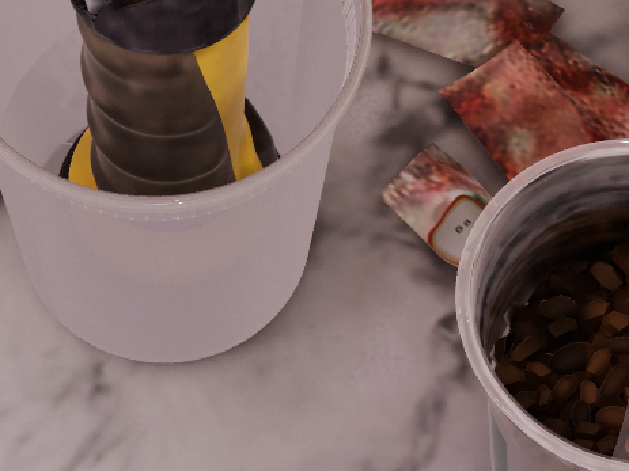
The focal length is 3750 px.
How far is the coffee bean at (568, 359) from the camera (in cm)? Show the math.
Actual size ≈ 1.3 cm
Edge pixels: (550, 369), (592, 348)
Size in pixels = sqrt((592 - 550)^2 + (369 - 348)^2) = 47 px
Distance from the camera = focal length * actual size / size in pixels = 3750 * 1.3 / 47 = 103.7 cm
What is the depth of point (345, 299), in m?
1.12
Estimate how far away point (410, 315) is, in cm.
111.6
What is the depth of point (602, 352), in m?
1.02
